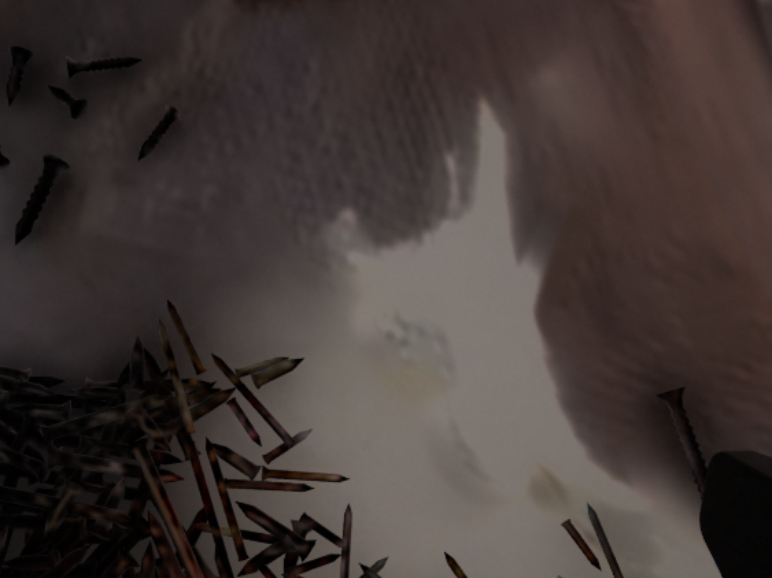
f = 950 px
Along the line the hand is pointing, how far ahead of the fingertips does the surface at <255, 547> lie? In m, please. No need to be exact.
0.07m
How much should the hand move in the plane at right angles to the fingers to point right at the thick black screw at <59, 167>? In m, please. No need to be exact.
0.05m to the left, 0.02m up
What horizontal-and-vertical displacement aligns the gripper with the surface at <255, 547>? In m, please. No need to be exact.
0.01m to the left, 0.05m down
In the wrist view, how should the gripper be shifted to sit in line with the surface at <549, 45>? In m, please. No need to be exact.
0.07m to the right, 0.04m up
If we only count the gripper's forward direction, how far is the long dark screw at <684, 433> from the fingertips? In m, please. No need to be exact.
0.08m
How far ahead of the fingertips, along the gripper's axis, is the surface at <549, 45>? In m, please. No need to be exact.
0.14m
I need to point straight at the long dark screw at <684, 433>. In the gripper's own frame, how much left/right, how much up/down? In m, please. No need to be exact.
0.08m to the right, 0.03m down
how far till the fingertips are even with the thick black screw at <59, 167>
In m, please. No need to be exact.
0.12m
